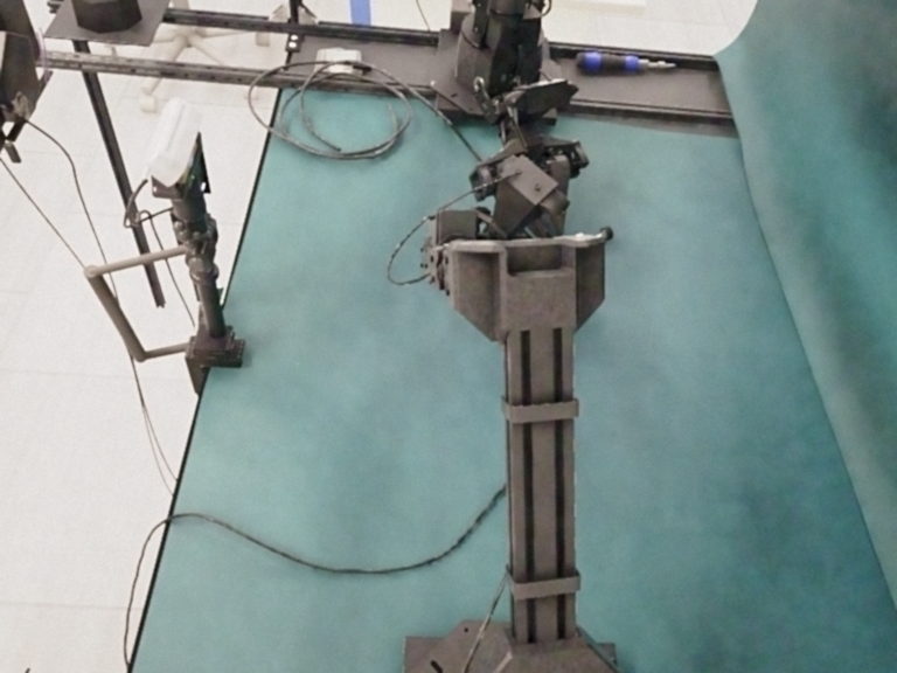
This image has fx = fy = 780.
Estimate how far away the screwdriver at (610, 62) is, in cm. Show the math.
Actual size: about 17.7 cm
Edge pixels: (574, 60), (677, 66)
Size in pixels = sqrt((677 - 574)^2 + (66 - 60)^2) = 103 px
Distance = focal length * actual size / size in pixels = 780 * 17.7 / 103 = 134.0 cm
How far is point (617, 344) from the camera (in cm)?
92.9
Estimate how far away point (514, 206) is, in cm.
83.3
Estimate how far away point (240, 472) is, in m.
0.783
